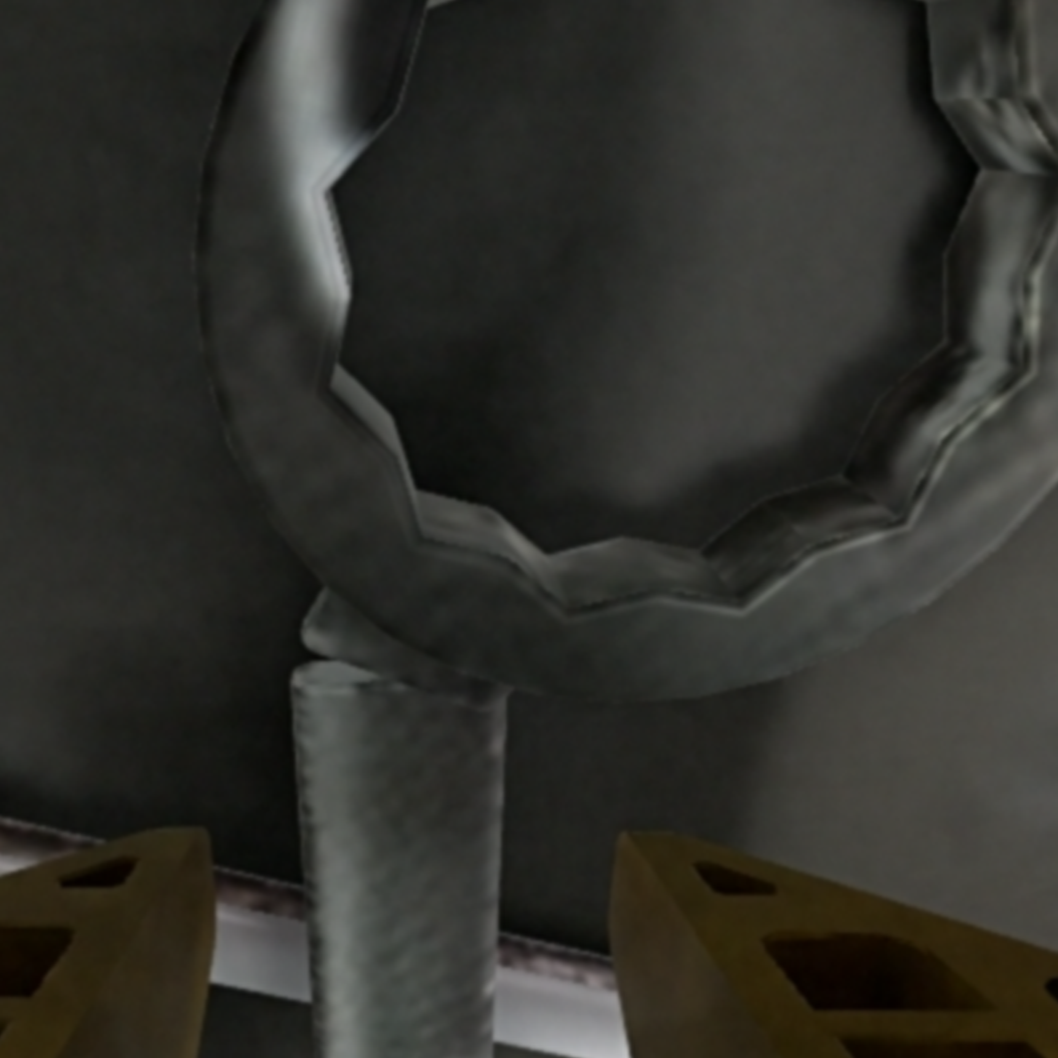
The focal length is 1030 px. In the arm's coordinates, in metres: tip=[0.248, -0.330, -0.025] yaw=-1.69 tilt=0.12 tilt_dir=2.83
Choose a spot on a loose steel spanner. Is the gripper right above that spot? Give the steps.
Loose steel spanner: at (398, 803)
Spot straight below the gripper: (407, 807)
Gap right in the image ~ -0.001 m
Gap up in the image ~ 0.001 m
Image right, in the arm's axes = (cos(yaw), sin(yaw)) = (cos(-1.69), sin(-1.69)) = (-0.119, -0.993)
Image up, in the arm's axes = (-sin(yaw), cos(yaw)) = (0.993, -0.119)
Move = gap right * image right + gap up * image up = -0.001 * (-0.119, -0.993) + 0.001 * (0.993, -0.119) = (0.001, 0.001) m
New position = tip + move = (0.248, -0.330) + (0.001, 0.001) = (0.249, -0.329) m
Length of the move = sqrt(0.001**2 + 0.001**2) = 0.001 m
Lined up (within 0.02 m)? 0.001 < 0.02, so yes
